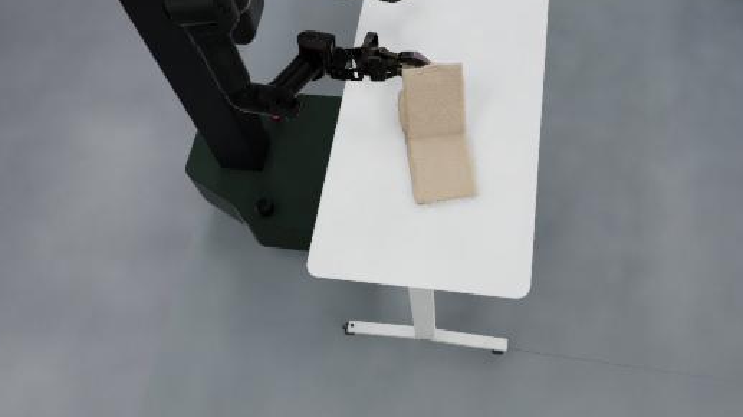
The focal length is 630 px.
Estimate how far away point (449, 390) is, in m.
2.318
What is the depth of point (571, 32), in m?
2.945
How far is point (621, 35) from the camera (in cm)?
290.9
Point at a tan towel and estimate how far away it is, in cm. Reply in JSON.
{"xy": [426, 127], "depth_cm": 178.3}
